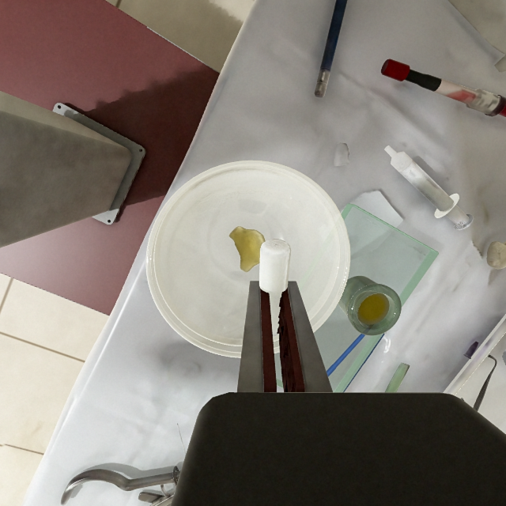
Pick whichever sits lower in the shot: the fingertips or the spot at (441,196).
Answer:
The fingertips.
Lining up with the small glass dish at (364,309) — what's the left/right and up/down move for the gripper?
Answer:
6.9 centimetres right / 6.1 centimetres down.
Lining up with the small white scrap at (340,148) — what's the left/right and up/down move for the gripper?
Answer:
5.3 centimetres right / 3.6 centimetres up.
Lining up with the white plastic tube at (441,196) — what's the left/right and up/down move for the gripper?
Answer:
12.7 centimetres right / 0.4 centimetres up.
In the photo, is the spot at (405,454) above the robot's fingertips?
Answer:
No.
